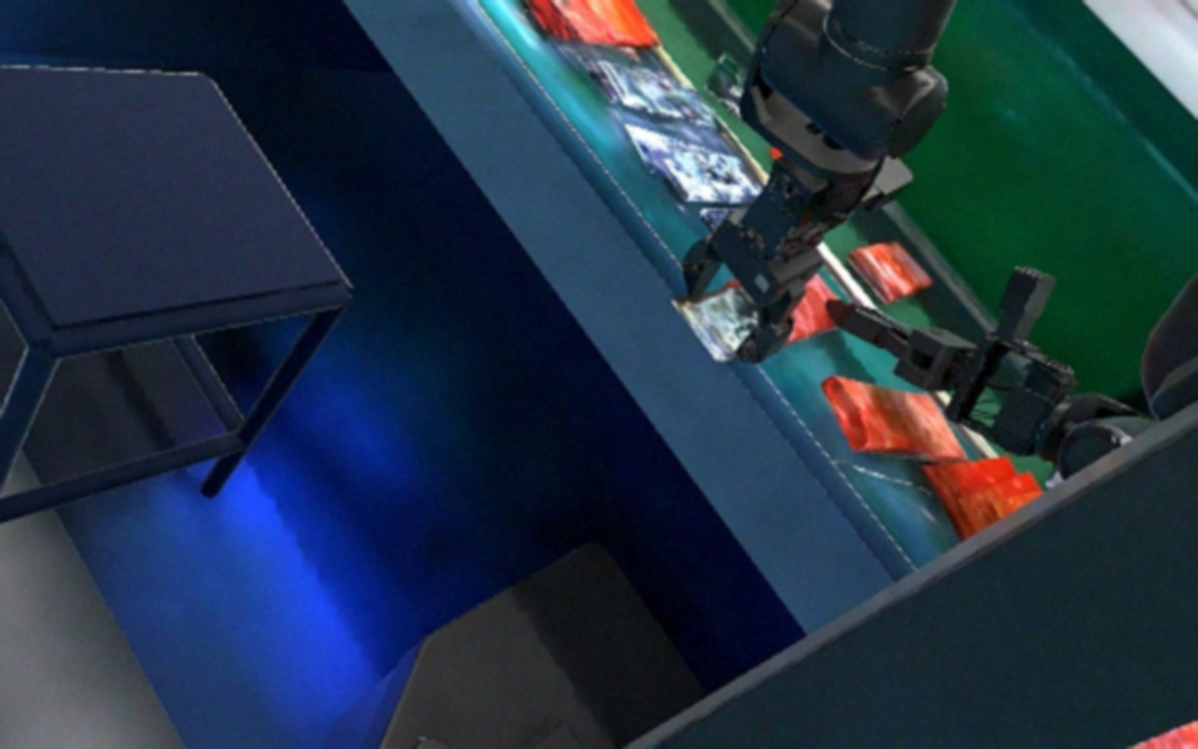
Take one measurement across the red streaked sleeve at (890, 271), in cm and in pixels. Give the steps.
Physical size ≈ 8.7 cm
Endpoints: (870, 246), (908, 294)
Apparent size = √((908 - 870)² + (294 - 246)²) = 61 px
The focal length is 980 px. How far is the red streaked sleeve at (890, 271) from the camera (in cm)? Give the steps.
Depth = focal length × physical size / apparent size = 980 × 8.7 / 61 = 139.8 cm
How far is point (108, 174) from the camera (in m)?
0.99
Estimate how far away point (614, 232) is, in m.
2.49
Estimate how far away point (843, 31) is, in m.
0.64
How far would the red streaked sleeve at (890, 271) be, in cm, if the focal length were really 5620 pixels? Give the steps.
Depth = focal length × physical size / apparent size = 5620 × 8.7 / 61 = 801.5 cm
